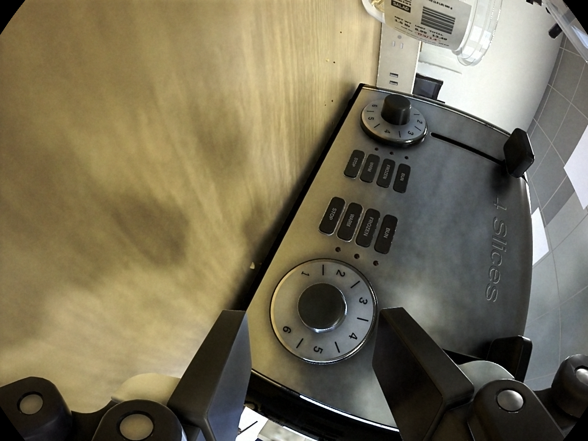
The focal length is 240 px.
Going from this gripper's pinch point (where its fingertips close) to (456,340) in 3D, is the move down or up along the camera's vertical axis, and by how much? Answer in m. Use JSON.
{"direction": "down", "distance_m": 0.024}

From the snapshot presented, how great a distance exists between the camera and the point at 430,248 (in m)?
0.11

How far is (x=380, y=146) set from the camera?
0.15 meters

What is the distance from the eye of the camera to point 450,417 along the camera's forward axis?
0.02 meters

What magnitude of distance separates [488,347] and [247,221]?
0.14m

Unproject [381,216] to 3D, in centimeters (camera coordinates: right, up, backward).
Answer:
(4.8, 0.2, -12.6)

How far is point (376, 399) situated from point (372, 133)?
15.8cm

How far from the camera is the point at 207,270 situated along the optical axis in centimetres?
9.5

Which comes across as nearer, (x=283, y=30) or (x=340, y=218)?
(x=283, y=30)

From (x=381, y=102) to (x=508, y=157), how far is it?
10.6 cm

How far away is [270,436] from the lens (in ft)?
1.74

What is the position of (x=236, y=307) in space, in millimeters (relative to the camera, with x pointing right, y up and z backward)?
(-34, -51, -133)

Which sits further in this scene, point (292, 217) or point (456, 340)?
point (292, 217)

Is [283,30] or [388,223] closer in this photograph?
[283,30]

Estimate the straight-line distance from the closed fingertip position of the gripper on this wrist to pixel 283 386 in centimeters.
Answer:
5.5

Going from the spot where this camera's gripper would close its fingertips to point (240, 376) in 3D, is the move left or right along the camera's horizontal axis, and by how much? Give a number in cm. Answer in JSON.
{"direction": "left", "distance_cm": 1.8}

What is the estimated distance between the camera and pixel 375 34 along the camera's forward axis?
0.722ft

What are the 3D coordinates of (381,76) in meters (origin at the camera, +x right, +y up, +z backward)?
(0.127, 0.212, -0.291)

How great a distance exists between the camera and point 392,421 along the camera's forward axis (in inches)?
3.07

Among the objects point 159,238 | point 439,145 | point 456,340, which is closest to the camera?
point 159,238

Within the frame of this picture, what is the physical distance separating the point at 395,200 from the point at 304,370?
0.339 ft

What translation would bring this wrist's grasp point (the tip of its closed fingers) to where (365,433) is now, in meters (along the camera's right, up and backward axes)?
(0.028, -0.066, -0.014)

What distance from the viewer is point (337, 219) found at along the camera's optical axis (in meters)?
0.13

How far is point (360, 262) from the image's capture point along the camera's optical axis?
0.384ft

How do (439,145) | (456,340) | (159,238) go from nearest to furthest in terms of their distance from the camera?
(159,238) → (456,340) → (439,145)

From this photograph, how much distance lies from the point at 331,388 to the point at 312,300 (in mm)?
47

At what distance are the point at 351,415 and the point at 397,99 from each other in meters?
0.19
